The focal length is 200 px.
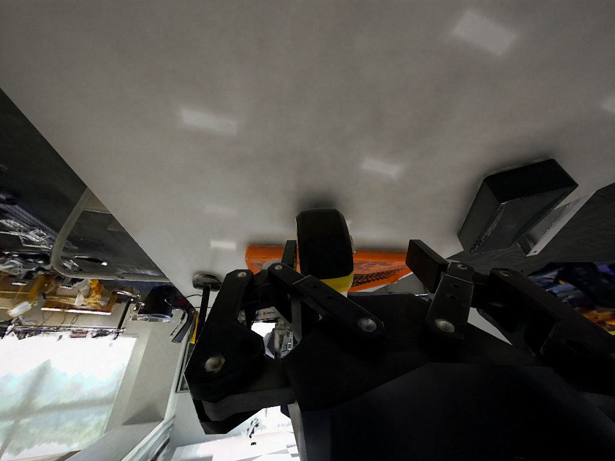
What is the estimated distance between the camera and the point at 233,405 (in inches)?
2.47

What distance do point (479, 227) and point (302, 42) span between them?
0.221 meters

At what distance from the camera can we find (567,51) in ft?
0.337

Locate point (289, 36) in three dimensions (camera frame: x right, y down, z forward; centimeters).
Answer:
(-0.8, -8.9, 9.3)

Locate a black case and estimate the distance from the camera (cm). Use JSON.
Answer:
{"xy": [544, 185], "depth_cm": 15.2}

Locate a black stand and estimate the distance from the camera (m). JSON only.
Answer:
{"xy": [201, 318], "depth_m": 0.349}

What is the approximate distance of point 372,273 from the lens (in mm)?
348

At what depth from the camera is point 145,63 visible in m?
0.099

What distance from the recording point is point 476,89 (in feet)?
0.381

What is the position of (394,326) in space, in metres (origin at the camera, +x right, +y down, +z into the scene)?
(0.033, 0.036, 0.077)

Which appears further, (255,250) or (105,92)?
(255,250)

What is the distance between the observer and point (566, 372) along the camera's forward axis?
0.065 m

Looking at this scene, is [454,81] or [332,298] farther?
[454,81]

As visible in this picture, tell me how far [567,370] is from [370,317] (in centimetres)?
6.2

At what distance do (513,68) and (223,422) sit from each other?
0.672 ft

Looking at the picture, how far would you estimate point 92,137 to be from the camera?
132 mm

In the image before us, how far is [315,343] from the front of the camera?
72 millimetres

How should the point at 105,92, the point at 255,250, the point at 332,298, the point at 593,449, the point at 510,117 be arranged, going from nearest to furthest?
the point at 593,449 < the point at 332,298 < the point at 105,92 < the point at 510,117 < the point at 255,250

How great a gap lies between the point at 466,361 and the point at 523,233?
22.6 cm
